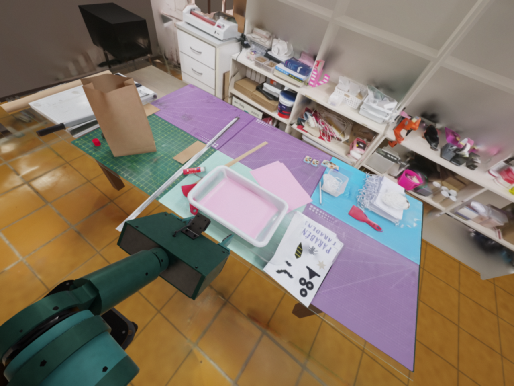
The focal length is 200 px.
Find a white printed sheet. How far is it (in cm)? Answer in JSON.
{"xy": [304, 279], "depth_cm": 84.4}
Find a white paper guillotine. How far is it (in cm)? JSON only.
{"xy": [74, 113], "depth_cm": 112.0}
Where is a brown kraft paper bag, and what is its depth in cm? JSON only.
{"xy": [117, 112], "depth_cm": 84.6}
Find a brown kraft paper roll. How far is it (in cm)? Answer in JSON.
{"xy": [19, 106], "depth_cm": 110.1}
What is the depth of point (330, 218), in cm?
105.5
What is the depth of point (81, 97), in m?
1.207
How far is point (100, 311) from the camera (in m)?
0.196
